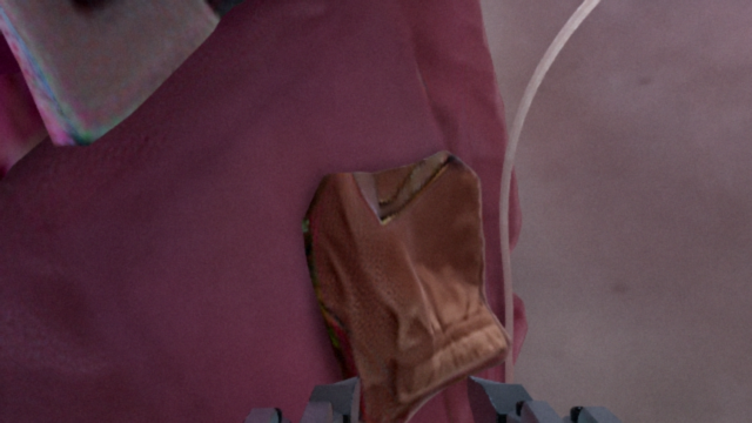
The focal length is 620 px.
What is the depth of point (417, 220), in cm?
34.5
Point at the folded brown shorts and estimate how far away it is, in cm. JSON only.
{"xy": [364, 233], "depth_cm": 28.7}
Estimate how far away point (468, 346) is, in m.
0.35
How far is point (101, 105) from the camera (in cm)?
11.8
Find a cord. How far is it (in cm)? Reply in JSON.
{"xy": [517, 122], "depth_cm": 39.0}
